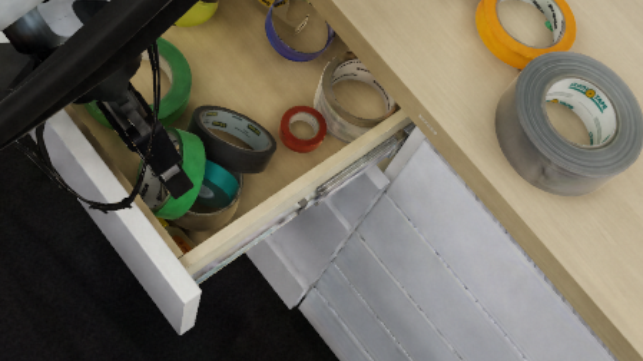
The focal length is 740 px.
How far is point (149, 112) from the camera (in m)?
0.639
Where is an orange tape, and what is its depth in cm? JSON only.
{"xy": [560, 23], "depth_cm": 80.5}
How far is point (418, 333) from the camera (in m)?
1.042
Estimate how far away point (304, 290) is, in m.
1.271
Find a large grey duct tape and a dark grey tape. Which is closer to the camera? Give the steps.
Large grey duct tape: at (543, 169), depth ~ 70.3 cm
Dark grey tape: at (238, 126), depth ~ 82.7 cm
Depths: 70.3 < 82.7
Closer to the camera: large grey duct tape
